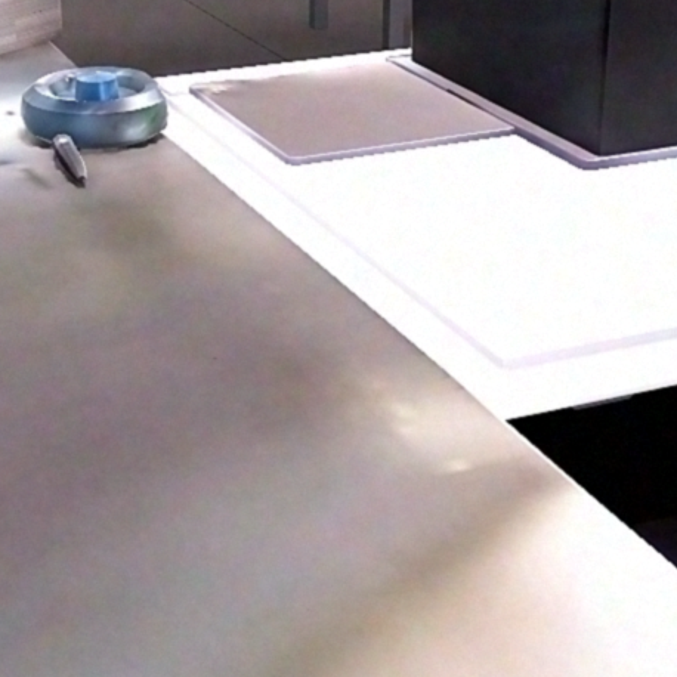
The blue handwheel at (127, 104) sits 115.1 cm from the camera.
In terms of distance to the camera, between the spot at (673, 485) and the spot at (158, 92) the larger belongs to the spot at (158, 92).
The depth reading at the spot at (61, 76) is 121.1 cm.
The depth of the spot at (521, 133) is 109.2 cm.
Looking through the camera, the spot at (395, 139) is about 107.0 cm away.
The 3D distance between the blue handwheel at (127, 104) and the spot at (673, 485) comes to 46.8 cm.
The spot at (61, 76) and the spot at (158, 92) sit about 8.9 cm from each other.
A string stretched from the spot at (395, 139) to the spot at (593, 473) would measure 25.8 cm.
